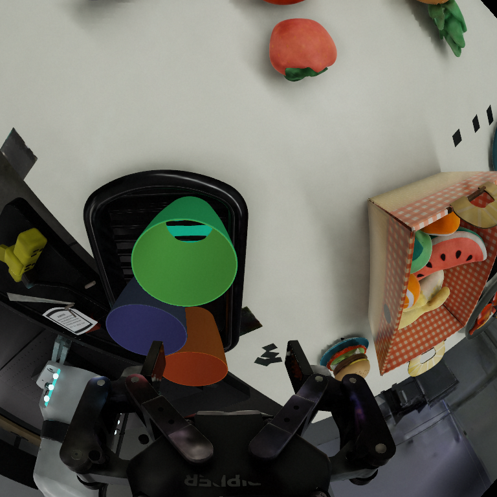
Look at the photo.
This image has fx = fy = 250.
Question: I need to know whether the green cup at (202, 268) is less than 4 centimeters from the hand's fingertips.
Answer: no

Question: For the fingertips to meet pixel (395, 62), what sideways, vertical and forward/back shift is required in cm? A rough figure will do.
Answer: You'd move 18 centimeters right, 26 centimeters up and 4 centimeters forward.

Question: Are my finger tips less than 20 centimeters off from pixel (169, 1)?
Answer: no

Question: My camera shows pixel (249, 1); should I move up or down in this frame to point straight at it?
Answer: Head up to aim at pixel (249, 1).

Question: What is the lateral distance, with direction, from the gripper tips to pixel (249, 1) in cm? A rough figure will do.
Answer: 2 centimeters right, approximately.

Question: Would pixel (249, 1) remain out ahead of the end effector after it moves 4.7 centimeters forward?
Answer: no

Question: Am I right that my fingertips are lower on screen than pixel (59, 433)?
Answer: No.

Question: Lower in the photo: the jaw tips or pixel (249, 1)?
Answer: In the photo, the jaw tips appear lower than pixel (249, 1).

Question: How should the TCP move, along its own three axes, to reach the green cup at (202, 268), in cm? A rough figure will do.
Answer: The hand-frame displacement from the fingertips to the green cup at (202, 268) is 2 centimeters left, 4 centimeters up and 6 centimeters forward.

